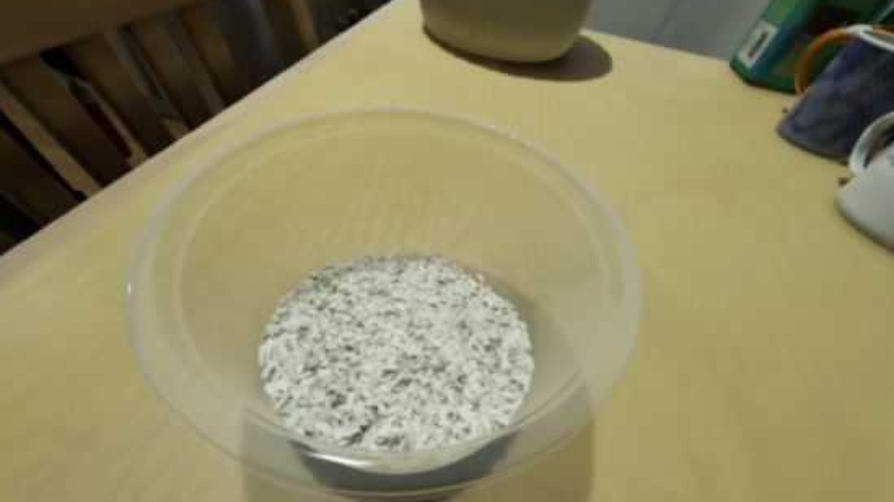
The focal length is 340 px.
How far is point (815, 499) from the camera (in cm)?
13.8
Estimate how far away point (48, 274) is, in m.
0.16
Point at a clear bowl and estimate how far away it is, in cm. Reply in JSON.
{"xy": [251, 198], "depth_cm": 11.9}
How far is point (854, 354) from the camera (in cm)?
18.9
